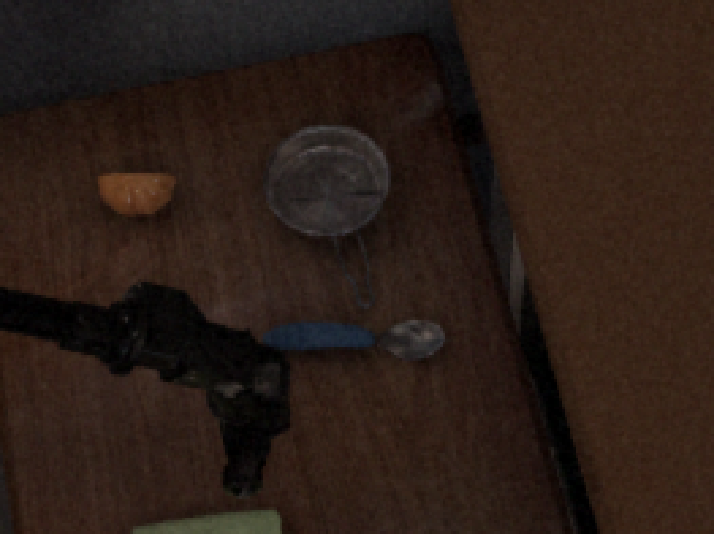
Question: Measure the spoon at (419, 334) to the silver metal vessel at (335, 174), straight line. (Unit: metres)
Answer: 0.16

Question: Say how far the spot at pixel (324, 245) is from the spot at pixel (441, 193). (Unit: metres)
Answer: 0.10

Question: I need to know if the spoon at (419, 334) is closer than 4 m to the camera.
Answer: Yes.

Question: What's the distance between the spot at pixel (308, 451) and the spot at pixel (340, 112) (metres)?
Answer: 0.30

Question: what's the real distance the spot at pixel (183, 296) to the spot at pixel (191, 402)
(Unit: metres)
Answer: 0.29

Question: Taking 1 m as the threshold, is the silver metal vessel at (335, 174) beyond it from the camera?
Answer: Yes.

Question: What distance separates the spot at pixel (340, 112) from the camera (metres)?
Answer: 1.83

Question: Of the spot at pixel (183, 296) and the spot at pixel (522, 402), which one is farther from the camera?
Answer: spot at pixel (522, 402)

